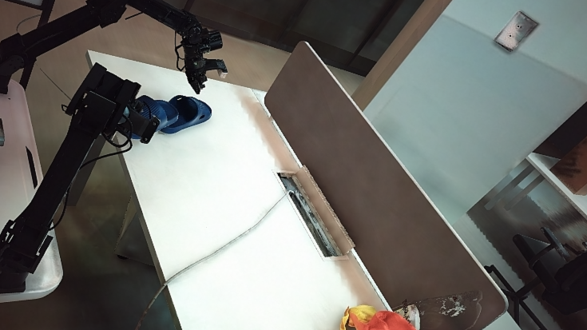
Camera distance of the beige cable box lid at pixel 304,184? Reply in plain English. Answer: I'd say 174 cm.
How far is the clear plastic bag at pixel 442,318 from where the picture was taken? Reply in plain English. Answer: I'd estimate 126 cm.
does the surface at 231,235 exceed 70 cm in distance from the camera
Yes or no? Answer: Yes.
